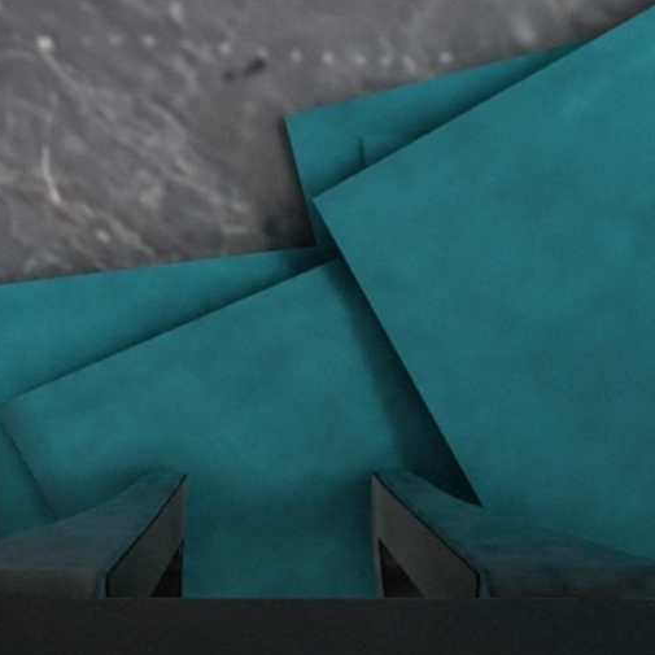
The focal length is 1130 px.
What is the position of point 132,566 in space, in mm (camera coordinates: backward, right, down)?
(-115, -20, 24)

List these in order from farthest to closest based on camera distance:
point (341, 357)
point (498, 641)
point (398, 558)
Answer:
point (341, 357) → point (398, 558) → point (498, 641)

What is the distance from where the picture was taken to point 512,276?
153 mm

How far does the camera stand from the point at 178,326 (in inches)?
6.82

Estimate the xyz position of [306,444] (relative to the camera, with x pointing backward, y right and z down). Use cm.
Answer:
(-17.1, -0.3, 1.8)

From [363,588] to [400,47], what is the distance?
8.3 centimetres

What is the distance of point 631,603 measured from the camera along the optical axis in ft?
0.310

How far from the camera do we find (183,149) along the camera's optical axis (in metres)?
0.169

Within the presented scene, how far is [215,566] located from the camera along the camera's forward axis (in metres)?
0.178

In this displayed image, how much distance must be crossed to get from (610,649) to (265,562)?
0.095 meters

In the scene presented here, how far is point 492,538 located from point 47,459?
3.24 inches

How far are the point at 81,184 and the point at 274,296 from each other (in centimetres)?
3.5

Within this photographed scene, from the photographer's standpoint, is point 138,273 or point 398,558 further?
point 138,273

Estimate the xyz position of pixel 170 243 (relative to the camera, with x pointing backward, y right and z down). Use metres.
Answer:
(-0.174, -0.024, -0.013)

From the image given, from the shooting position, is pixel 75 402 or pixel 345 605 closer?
pixel 345 605

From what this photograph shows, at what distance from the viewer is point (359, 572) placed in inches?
7.02

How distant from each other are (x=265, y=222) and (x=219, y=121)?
0.017 m

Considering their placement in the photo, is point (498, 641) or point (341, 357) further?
point (341, 357)

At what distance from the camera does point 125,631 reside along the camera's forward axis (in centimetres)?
8.9

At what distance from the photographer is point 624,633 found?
0.091 meters

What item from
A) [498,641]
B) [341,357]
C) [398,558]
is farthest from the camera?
[341,357]

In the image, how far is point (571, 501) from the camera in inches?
6.06
